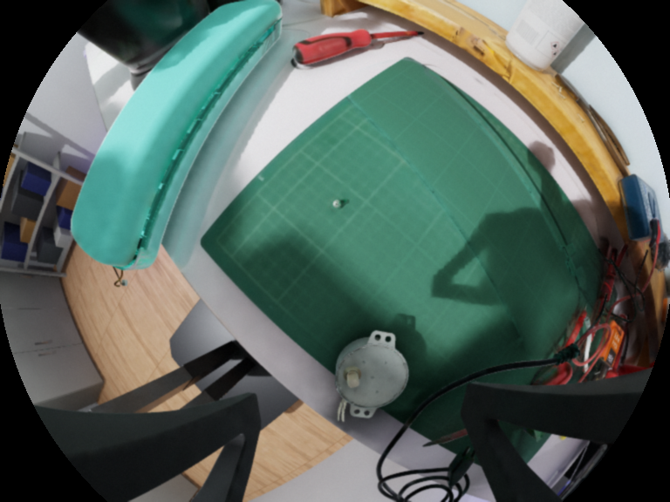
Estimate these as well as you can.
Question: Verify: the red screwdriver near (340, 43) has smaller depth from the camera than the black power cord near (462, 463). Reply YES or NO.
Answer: NO.

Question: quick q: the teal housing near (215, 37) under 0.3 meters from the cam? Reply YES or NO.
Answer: YES.

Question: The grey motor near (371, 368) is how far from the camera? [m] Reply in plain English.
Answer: The grey motor near (371, 368) appears at a camera distance of 0.138 meters.

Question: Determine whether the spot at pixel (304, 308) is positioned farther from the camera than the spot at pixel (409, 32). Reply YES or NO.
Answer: NO.

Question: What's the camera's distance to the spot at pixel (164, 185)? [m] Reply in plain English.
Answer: Along the camera's viewing axis, the spot at pixel (164, 185) is 0.149 meters out.

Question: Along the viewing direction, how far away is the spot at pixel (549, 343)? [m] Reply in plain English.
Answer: The range from the camera to the spot at pixel (549, 343) is 0.154 meters.

